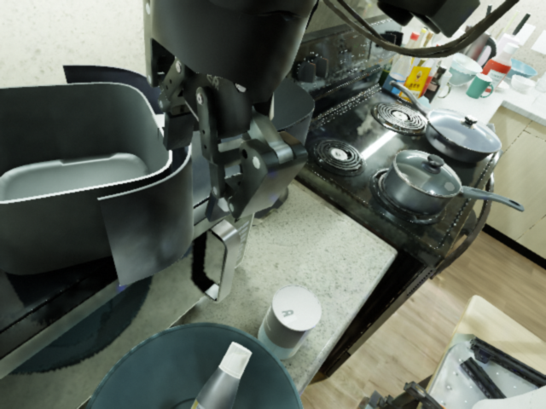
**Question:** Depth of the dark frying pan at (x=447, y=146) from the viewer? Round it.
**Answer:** 1.15 m.

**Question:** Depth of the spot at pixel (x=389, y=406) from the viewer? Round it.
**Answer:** 0.75 m.

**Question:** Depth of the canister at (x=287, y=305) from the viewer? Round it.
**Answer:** 0.58 m.

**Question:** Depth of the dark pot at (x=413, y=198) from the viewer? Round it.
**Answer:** 0.89 m.

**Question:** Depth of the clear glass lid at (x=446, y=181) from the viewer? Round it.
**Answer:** 0.89 m.

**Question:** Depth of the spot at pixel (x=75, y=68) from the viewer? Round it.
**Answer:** 0.45 m.

